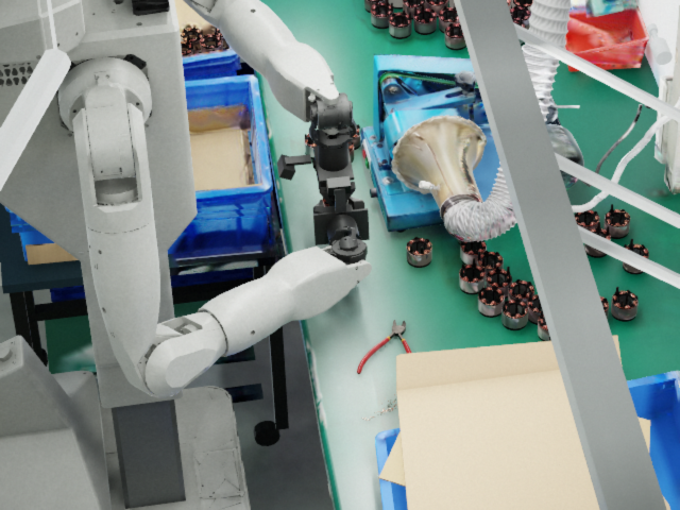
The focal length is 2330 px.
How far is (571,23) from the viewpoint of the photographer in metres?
4.917

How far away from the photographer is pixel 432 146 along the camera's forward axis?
4.377 metres

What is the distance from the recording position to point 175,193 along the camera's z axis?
4.096 meters

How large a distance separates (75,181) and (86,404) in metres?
0.755

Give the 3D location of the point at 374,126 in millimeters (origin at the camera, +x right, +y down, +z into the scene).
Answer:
(68, -253, 4614)

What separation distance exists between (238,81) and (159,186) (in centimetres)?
80.0

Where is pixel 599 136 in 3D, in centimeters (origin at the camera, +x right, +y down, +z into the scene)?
(52.2, -23.8, 469.0)

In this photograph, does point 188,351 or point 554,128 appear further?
point 554,128

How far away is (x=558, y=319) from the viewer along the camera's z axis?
8.584 feet

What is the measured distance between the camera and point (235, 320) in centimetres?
406.1

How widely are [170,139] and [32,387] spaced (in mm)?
676

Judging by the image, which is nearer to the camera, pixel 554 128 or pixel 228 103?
pixel 554 128

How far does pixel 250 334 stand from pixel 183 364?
0.490 feet

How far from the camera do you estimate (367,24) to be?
4984 millimetres

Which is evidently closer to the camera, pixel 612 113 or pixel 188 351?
pixel 188 351

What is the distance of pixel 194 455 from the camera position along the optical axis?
476.6 centimetres

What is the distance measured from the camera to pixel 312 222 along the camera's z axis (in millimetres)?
4524
